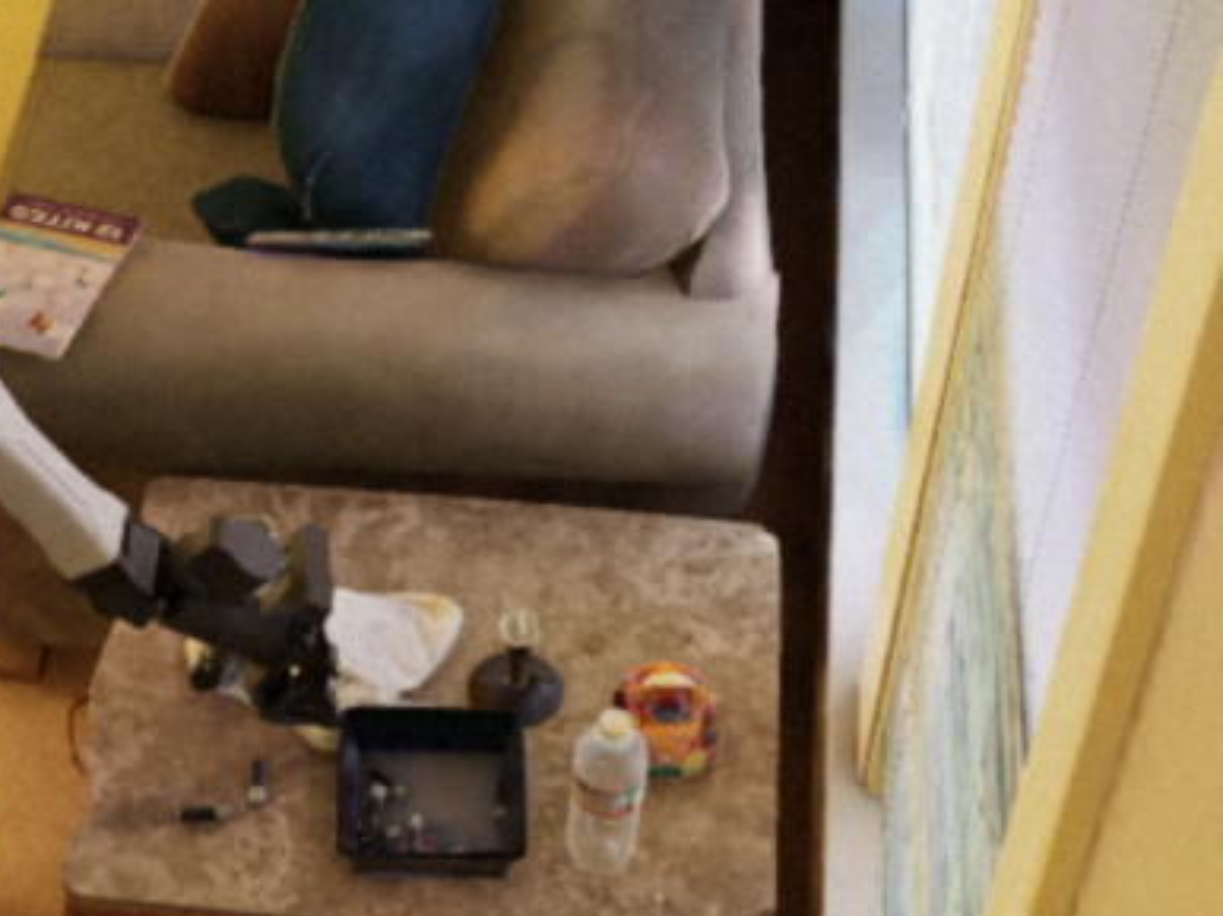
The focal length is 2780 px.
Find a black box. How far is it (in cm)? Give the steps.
Pixel: (441, 746)
Endpoints: (335, 792), (525, 792)
Size in pixels = 525 - 335 = 190 px
True size ≈ 17.3 cm
Distance from the camera = focal length * true size / size in pixels = 2780 * 17.3 / 190 = 253.1 cm
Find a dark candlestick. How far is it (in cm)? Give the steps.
Pixel: (537, 698)
Endpoints: (477, 665), (563, 703)
Size in pixels = sqrt((563 - 477)^2 + (703 - 665)^2) = 94 px
True size ≈ 9.2 cm
Distance from the camera = focal length * true size / size in pixels = 2780 * 9.2 / 94 = 272.1 cm
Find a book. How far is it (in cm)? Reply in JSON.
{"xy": [11, 277], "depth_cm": 287.1}
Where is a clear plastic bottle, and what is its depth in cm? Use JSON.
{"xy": [594, 816], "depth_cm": 246.1}
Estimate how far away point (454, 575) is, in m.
2.774
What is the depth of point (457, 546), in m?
2.798
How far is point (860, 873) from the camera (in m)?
2.579
